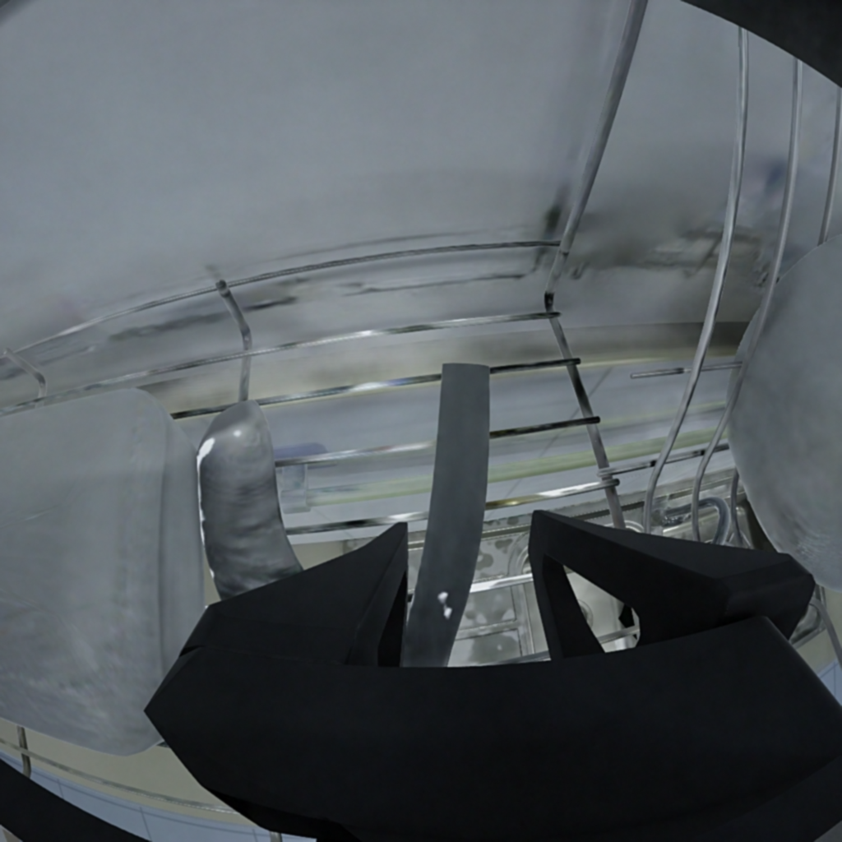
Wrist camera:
the surface at (583, 463) L-R distance from jaws: Right 115 millimeters.
Image-frame vertical shift to point the fingers at the surface at (461, 553): Down.
left or right from the gripper to the surface at (184, 412): Left.
distance from fingertips to the dark grey utensil: 19 millimeters.
forward end effector travel left to the surface at (461, 553): 11 millimeters.
Up/down (gripper camera) from the gripper axis to the surface at (184, 412): Up.
